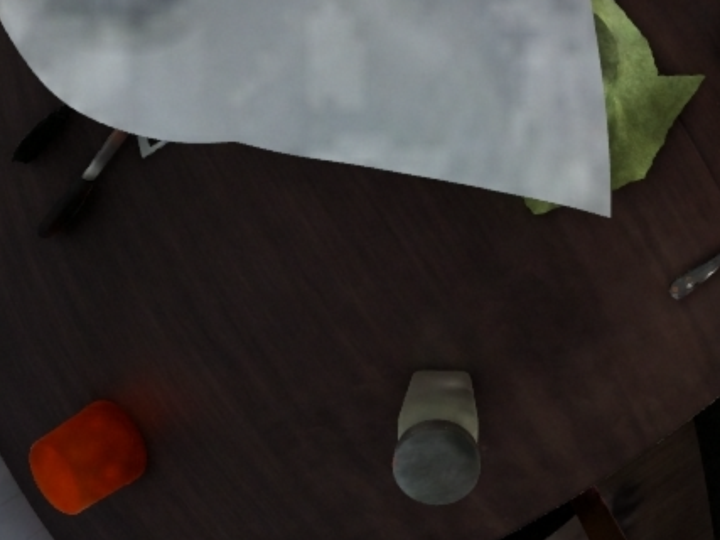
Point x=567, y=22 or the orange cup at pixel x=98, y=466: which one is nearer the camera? Point x=567, y=22
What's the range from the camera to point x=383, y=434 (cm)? 31.1 centimeters
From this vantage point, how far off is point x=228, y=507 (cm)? 34.2 centimeters
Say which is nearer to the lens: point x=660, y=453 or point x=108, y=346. Point x=108, y=346
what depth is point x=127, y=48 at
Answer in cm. 19.3 centimeters
